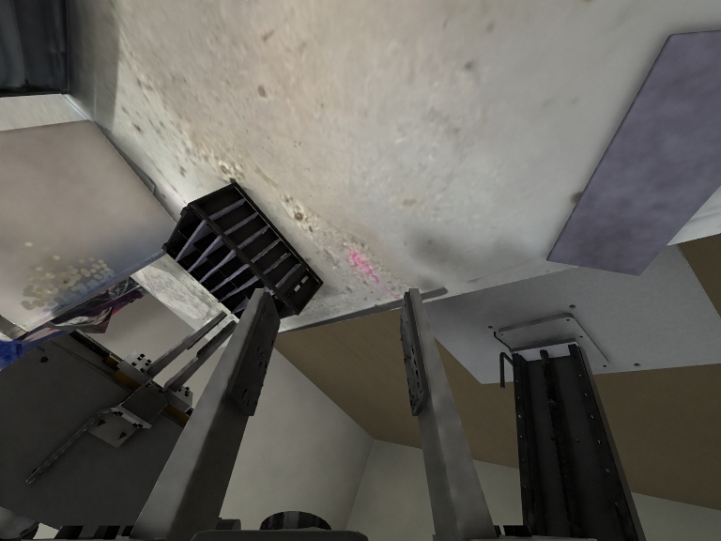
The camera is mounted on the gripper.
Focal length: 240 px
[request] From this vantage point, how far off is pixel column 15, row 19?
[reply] 178 mm.
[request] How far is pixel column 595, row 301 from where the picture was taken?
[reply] 510 mm.
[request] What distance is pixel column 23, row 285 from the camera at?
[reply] 209 mm.
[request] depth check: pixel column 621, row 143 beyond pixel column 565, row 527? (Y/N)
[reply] N.
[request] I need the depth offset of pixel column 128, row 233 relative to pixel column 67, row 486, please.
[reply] 96 mm.
